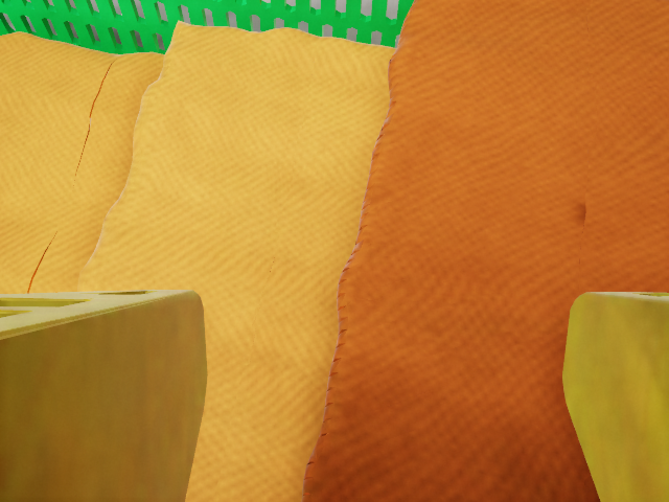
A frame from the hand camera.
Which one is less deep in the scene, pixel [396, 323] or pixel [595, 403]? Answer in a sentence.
I'd say pixel [595, 403].
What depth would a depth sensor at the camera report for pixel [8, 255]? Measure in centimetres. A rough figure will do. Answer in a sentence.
It's roughly 18 cm from the lens.
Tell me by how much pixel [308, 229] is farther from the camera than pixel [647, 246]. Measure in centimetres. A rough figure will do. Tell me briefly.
by 3 cm
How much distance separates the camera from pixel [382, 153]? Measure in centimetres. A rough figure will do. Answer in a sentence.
I'd say 13 cm.
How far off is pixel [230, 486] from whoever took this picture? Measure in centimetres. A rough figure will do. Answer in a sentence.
Pixel [230, 486] sits about 13 cm away.
